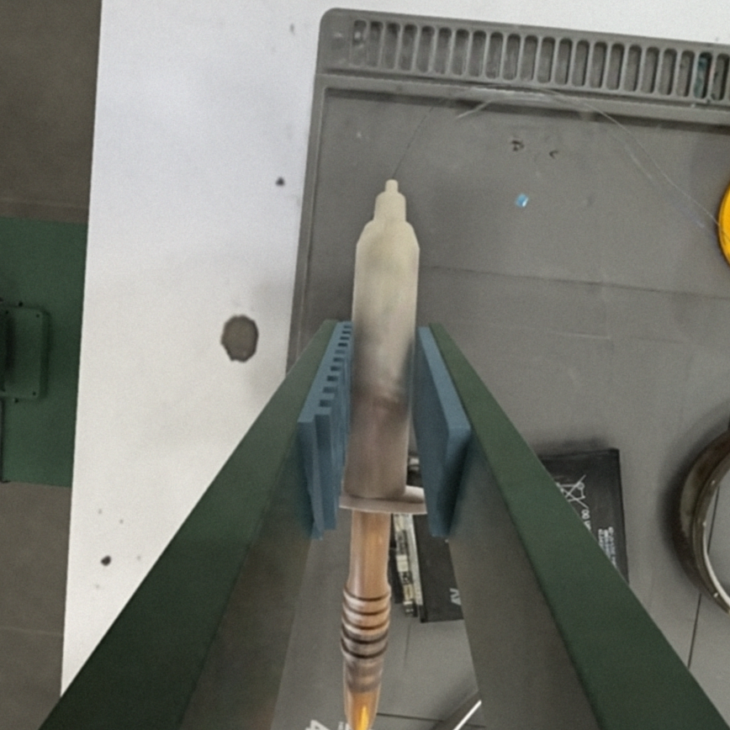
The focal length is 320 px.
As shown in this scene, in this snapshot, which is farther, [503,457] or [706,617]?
[706,617]

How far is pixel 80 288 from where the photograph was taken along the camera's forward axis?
2.156ft

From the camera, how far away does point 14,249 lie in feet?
2.200

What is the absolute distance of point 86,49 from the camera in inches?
38.09

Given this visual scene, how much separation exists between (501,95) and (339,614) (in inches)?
8.37

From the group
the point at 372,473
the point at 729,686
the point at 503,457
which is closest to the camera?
the point at 503,457

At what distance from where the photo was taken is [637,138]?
12.9 cm

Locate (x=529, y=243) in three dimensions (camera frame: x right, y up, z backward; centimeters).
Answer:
(6.6, 4.5, -12.9)

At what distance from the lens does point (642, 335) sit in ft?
0.407

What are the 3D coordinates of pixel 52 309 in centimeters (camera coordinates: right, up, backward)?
(-59.5, 9.4, -65.8)

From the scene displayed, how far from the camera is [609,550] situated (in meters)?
0.113

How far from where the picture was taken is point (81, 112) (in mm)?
958

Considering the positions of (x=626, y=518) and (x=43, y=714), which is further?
(x=43, y=714)

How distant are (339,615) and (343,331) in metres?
0.123

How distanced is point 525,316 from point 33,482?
91.9 centimetres

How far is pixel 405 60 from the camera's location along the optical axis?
0.136 metres

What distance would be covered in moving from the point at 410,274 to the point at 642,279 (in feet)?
0.343
